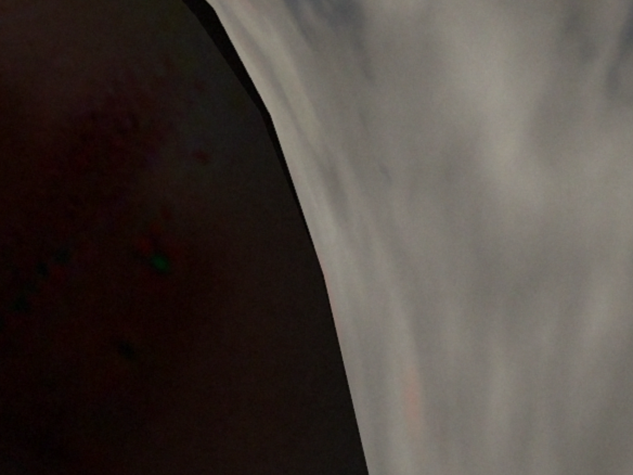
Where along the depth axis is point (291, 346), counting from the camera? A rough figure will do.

61 centimetres

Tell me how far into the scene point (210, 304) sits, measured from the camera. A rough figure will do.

61 centimetres

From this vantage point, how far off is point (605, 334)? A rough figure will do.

54 centimetres

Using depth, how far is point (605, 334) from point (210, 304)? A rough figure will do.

9 centimetres

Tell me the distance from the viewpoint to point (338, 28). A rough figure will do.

52 centimetres

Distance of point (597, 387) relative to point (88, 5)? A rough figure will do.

11 centimetres

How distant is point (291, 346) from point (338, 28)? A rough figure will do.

10 centimetres

